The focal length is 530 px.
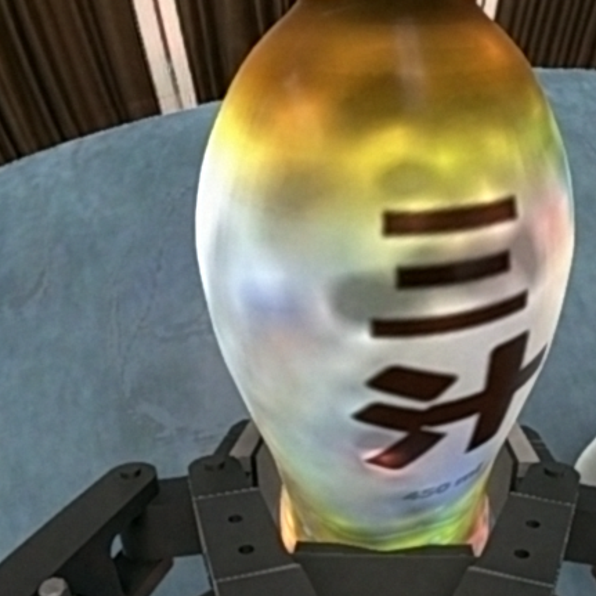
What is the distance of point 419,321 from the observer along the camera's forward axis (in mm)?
65

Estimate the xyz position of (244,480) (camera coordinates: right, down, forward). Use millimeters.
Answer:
(-12, 37, 104)

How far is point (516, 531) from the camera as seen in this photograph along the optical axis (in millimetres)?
72

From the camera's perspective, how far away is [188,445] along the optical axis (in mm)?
255

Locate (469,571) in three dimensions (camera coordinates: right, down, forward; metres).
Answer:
(0.022, 0.036, 0.061)

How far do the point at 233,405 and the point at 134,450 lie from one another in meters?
0.056

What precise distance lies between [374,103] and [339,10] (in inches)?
0.59

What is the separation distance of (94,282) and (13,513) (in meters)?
0.151

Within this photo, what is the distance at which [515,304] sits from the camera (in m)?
0.067

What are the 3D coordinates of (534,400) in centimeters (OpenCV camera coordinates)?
(11.8, 5.0, 24.5)

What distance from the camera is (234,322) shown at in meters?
0.079

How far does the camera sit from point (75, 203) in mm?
389

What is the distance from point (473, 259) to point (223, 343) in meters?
0.045

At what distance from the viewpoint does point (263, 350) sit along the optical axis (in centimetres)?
7.7

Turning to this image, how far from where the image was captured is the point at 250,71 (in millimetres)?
69

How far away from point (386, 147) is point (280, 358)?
33 millimetres

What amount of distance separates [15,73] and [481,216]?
87.6cm

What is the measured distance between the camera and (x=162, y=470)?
248 millimetres
